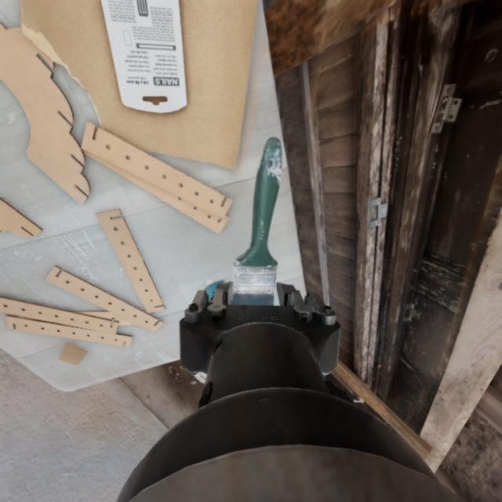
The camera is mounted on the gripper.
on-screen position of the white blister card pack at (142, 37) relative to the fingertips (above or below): above
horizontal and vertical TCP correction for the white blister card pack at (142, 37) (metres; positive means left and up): [+0.117, +0.262]
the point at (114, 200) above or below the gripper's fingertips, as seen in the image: above
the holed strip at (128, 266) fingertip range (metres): 0.232
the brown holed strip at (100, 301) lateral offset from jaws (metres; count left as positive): +0.269
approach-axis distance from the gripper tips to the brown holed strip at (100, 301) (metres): 0.121
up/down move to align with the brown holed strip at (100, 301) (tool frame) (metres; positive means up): -0.066
